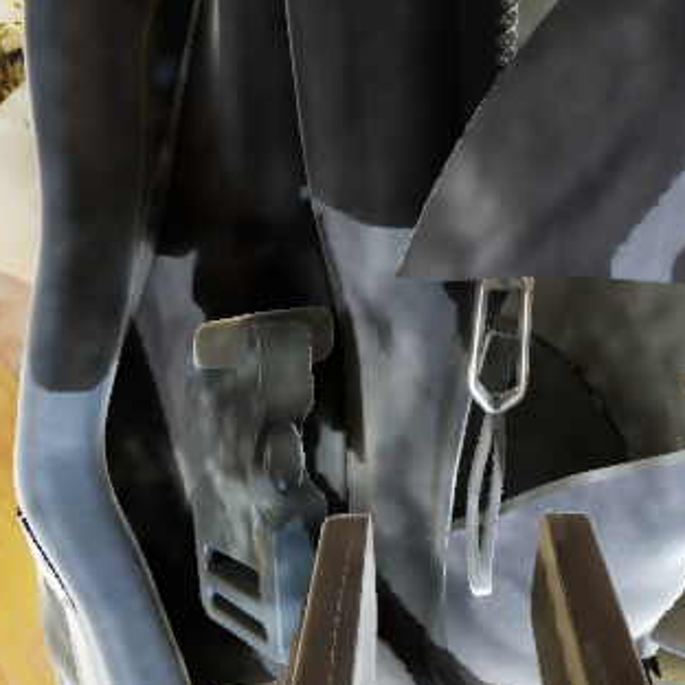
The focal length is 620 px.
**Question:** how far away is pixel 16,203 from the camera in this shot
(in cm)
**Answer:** 47.4

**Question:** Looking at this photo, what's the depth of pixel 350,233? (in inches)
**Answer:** 3.6

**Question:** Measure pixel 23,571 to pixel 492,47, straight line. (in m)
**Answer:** 1.819

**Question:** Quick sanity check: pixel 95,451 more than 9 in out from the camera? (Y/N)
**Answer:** N

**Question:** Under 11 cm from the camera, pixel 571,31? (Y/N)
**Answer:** Y

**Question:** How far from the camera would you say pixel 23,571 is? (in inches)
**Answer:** 62.6

